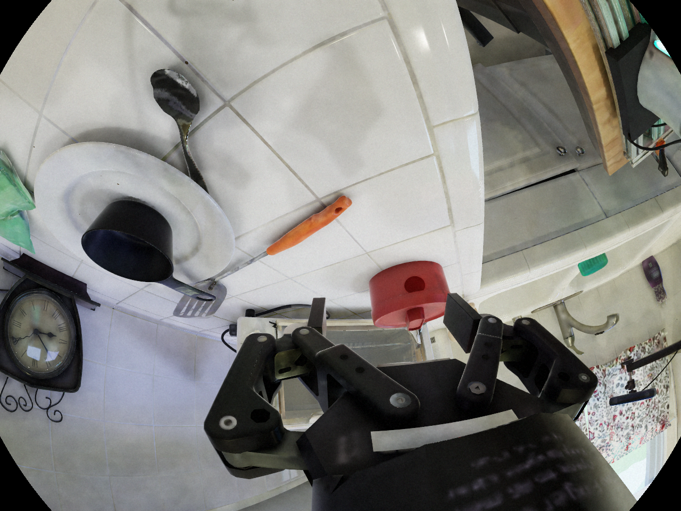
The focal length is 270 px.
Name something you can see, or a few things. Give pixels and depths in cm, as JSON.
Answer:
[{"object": "red container", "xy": [392, 303], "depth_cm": 32.5}, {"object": "black clock", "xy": [61, 345], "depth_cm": 22.4}, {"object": "black measuring cup", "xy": [119, 228], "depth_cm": 14.5}, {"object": "fish slice", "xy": [309, 228], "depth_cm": 23.0}, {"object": "metal spoon", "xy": [171, 96], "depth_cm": 11.3}]

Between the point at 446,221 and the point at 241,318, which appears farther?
the point at 241,318

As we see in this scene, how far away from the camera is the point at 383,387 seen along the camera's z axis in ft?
0.241

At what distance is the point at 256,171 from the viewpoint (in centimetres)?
18.4

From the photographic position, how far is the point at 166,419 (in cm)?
39.8

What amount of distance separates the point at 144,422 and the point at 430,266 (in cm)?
59.7

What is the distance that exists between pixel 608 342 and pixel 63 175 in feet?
4.967

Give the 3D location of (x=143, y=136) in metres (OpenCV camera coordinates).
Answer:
(-0.135, -0.081, 0.134)

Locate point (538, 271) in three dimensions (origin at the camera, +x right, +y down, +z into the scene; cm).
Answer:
(42.6, 3.5, 46.2)

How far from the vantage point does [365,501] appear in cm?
3.2

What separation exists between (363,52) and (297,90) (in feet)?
0.143

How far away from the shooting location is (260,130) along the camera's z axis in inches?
6.02

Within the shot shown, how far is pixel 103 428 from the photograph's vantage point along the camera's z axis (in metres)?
0.265

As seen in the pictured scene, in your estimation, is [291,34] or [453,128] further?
[453,128]

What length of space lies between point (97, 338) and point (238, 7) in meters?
0.548

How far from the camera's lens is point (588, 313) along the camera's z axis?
76.4 centimetres

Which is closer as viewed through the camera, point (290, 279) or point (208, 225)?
point (208, 225)

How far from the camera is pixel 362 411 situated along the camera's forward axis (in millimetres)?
71
